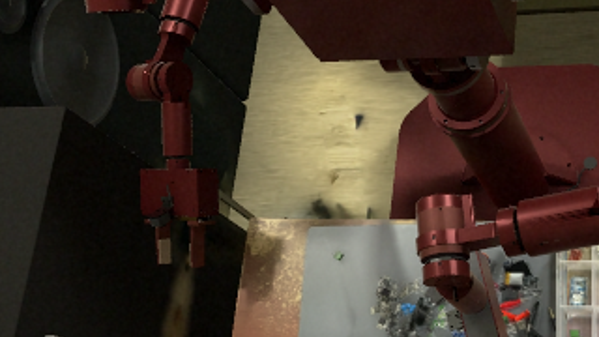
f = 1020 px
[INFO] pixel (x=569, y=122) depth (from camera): 213 cm
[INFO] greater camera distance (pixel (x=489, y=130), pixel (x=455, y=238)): pixel (x=489, y=130)
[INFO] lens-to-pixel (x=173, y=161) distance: 162 cm
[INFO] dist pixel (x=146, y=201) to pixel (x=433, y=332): 50 cm
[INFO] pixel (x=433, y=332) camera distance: 155 cm
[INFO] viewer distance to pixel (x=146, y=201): 166 cm
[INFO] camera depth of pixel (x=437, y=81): 156 cm
